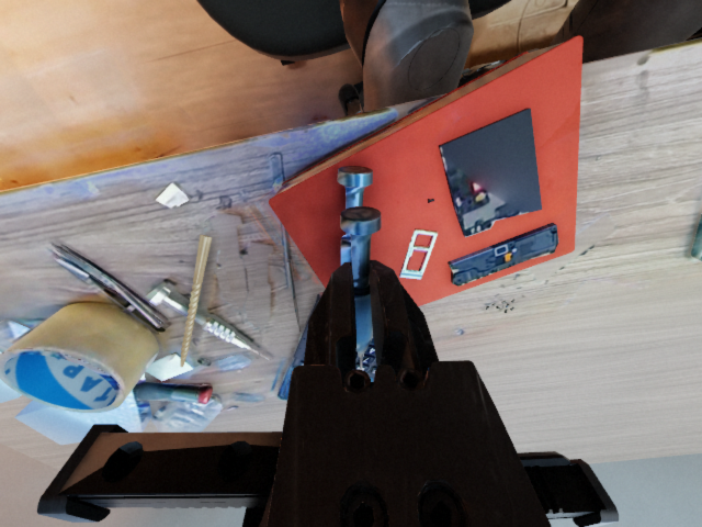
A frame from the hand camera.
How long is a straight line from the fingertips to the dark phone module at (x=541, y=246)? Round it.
12 centimetres.
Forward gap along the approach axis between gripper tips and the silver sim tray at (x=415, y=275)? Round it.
3 centimetres.
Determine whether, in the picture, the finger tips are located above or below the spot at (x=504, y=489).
Above.
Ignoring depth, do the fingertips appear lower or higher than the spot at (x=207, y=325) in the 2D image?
Higher.
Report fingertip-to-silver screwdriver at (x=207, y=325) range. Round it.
18 centimetres.
